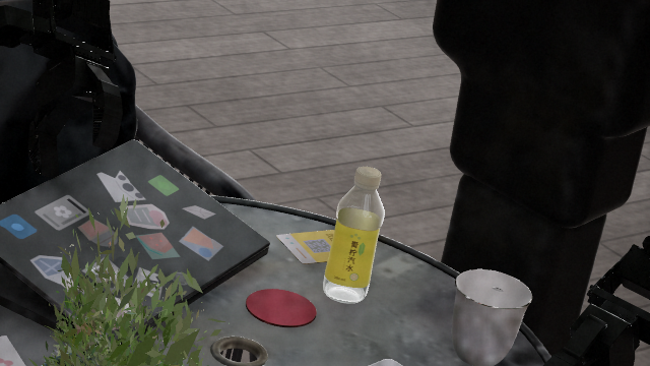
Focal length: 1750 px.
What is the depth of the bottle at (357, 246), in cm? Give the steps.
Actual size: about 5.4 cm
Opposite edges: (332, 240), (375, 250)
Apparent size = sqrt((375 - 332)^2 + (250 - 240)^2) = 44 px
Depth = focal length * actual size / apparent size = 1750 * 5.4 / 44 = 214.8 cm
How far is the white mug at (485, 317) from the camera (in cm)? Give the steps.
Actual size: about 8.1 cm
Opposite edges: (453, 315), (521, 321)
Apparent size = sqrt((521 - 453)^2 + (321 - 315)^2) = 68 px
Depth = focal length * actual size / apparent size = 1750 * 8.1 / 68 = 208.5 cm
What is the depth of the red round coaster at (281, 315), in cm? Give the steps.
Actual size: about 8.9 cm
Opposite edges: (245, 308), (315, 308)
Apparent size = 315 - 245 = 70 px
Depth = focal length * actual size / apparent size = 1750 * 8.9 / 70 = 222.5 cm
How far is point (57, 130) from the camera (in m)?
2.17
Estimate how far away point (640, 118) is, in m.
2.13
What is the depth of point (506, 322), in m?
2.03
